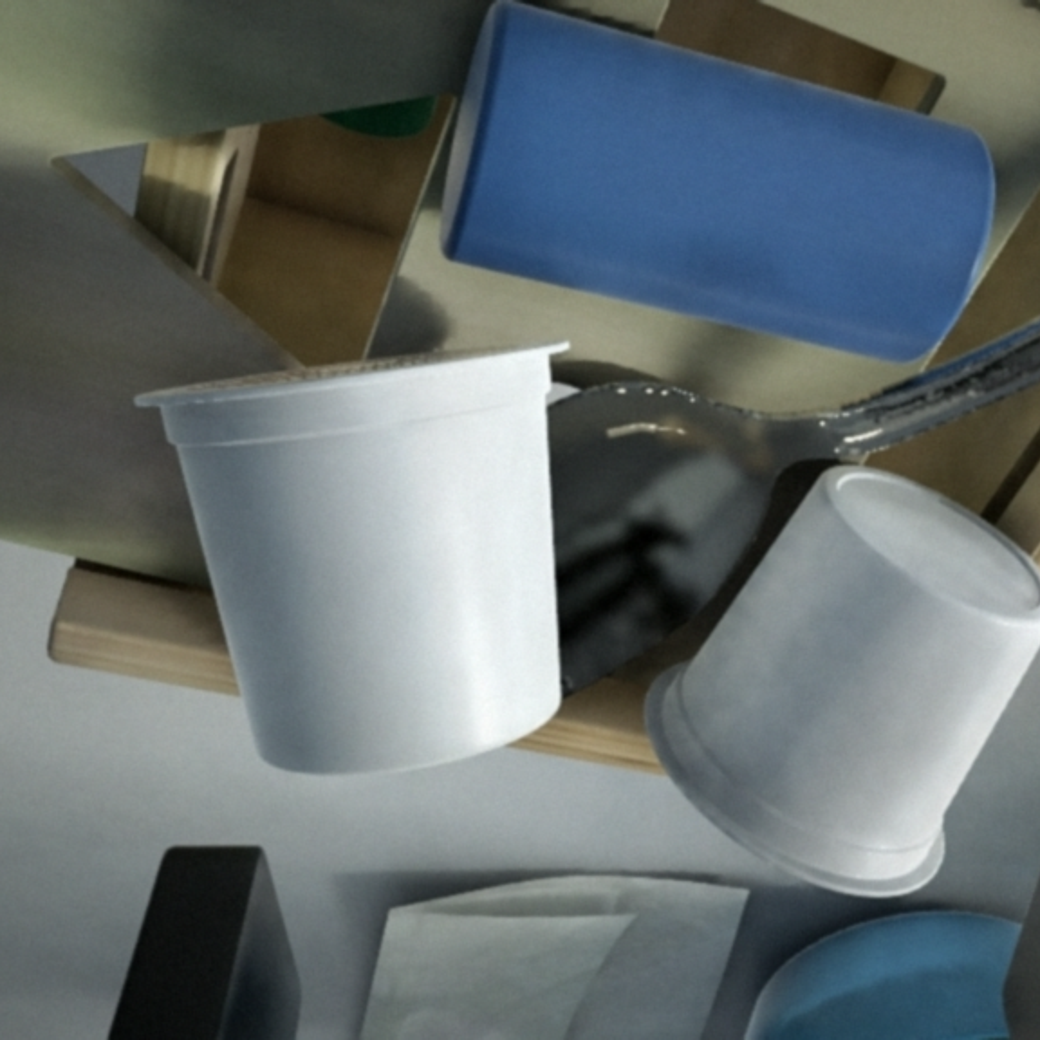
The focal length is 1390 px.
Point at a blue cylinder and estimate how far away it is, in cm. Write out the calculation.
Location: (562, 112)
Edge pixels: (456, 124), (983, 256)
Size in pixels = √((983 - 456)² + (256 - 124)²) = 543 px
Real size ≈ 5.9 cm
Depth = focal length · real size / size in pixels = 1390 · 5.9 / 543 = 15.1 cm
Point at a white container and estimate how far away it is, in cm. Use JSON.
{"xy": [824, 649], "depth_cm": 18.4}
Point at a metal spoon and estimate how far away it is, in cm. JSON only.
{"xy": [636, 537], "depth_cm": 21.2}
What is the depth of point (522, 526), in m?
0.157
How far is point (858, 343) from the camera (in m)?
0.161
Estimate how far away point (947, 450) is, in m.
0.234
